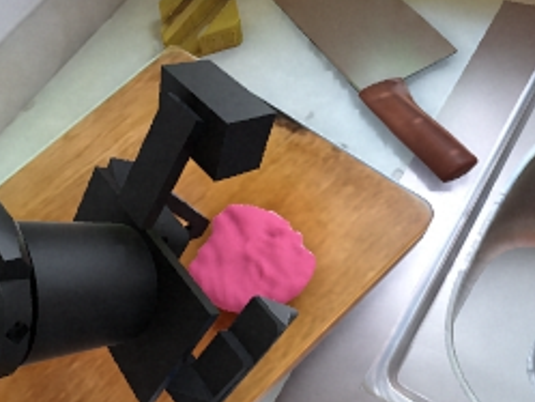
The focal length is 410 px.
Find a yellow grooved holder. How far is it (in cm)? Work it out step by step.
Location: (205, 18)
Edge pixels: (161, 30), (238, 11)
Size in pixels = sqrt((238 - 161)^2 + (30 - 11)^2) = 79 px
Physical size: about 8.6 cm
Distance from the camera = focal length * physical size / size in pixels = 410 * 8.6 / 79 = 44.6 cm
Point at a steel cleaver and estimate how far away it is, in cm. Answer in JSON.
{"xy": [377, 61], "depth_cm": 38.2}
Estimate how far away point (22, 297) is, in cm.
13.2
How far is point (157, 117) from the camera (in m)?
0.15
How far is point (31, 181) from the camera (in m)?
0.39
